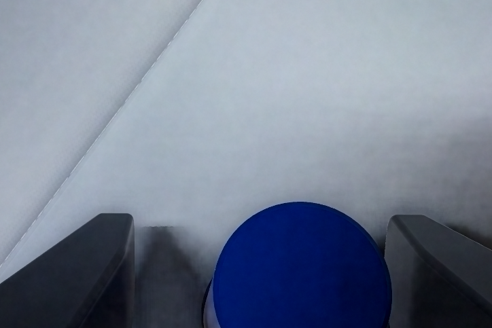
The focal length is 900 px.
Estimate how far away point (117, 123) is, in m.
0.121
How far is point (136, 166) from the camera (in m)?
0.120
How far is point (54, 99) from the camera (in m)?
0.136
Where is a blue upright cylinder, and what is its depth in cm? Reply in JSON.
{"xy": [297, 278], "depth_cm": 8.1}
